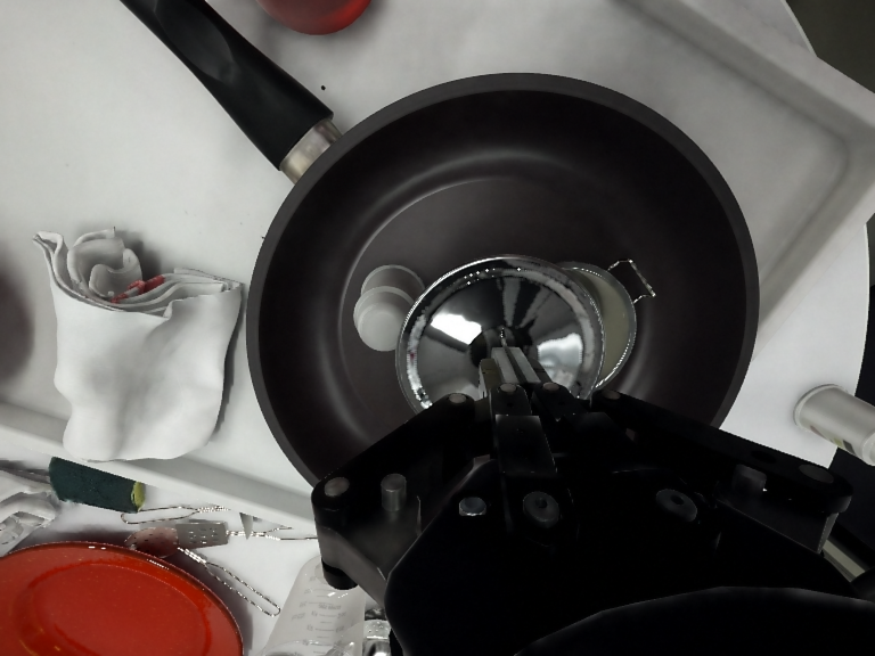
### Looking at the image, how far left or right of the fingertips is the white shaker near <850, 415>?
A: 28.9cm to the left B: 28.9cm to the right
B: 28.9cm to the right

### Can you tell me how I should move the hand, sideways, vertically and forward or back, to get to the small slotted spatula near <220, 530>?
A: 23.0cm to the left / 21.7cm down / 10.8cm forward B: 23.0cm to the left / 21.7cm up / 10.8cm forward C: 23.0cm to the right / 21.7cm down / 10.8cm forward D: 23.0cm to the right / 21.7cm up / 10.8cm forward
A: 23.0cm to the left / 21.7cm down / 10.8cm forward

### How far is the white cloth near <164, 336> from the end of the gripper fingers?
A: 21.5cm B: 13.1cm
A: 21.5cm

### How far does the TCP still need to travel forward to reach the level of the white shaker near <850, 415>?
A: 4.8cm B: 8.1cm C: 1.6cm D: 2.8cm
B: 8.1cm

